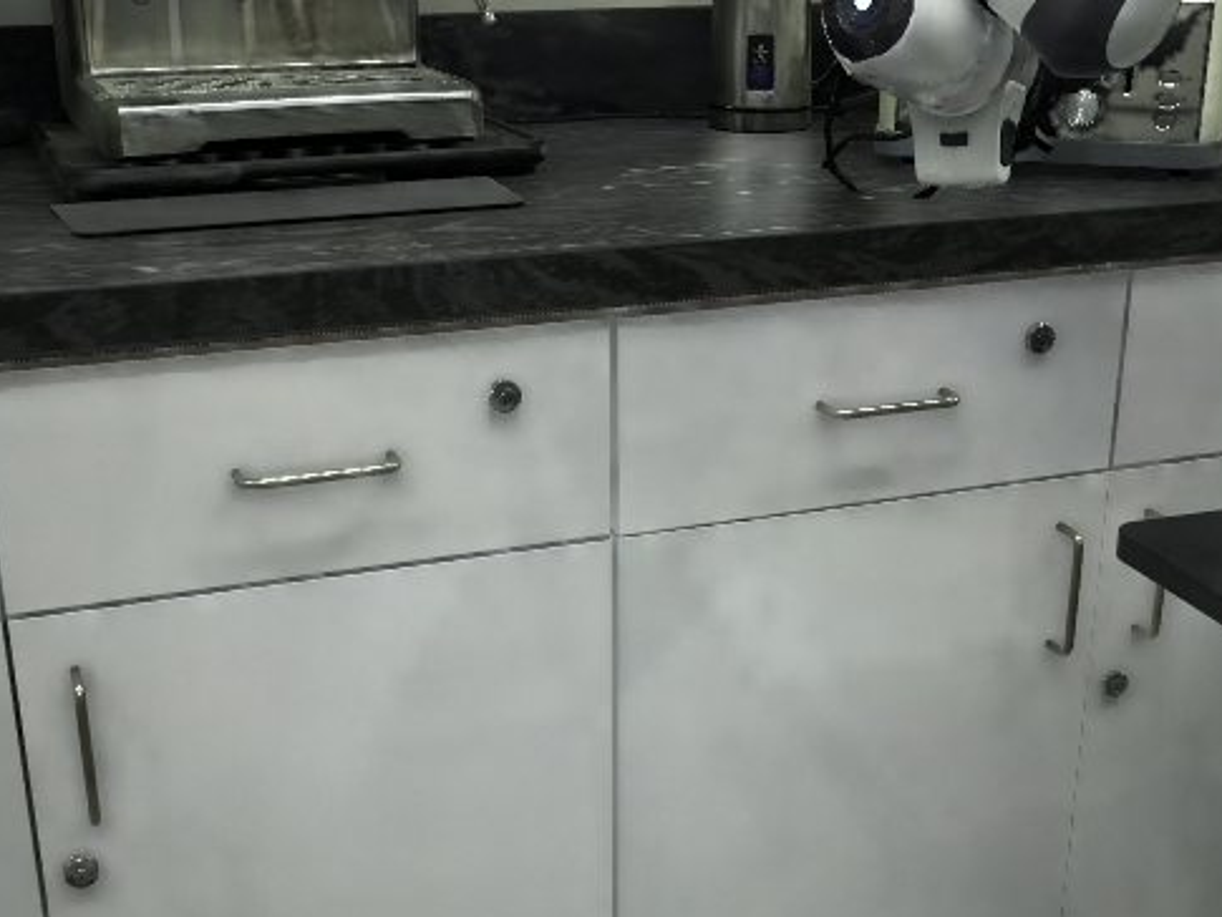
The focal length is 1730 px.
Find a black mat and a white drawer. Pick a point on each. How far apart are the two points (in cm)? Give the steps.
Black mat: at (331, 207), depth: about 124.5 cm
White drawer: at (961, 396), depth: about 128.2 cm
Gap across the image: about 48.0 cm
Depth gap = 128.2 - 124.5 = 3.7 cm
Straight-line distance = sqrt(gap across the image^2 + depth gap^2) = sqrt(48.0^2 + 3.7^2) = 48.1 cm
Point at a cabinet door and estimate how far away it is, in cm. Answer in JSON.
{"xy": [878, 812], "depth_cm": 139.2}
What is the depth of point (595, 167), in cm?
143.9
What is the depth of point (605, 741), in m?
1.277
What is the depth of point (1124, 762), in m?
1.469
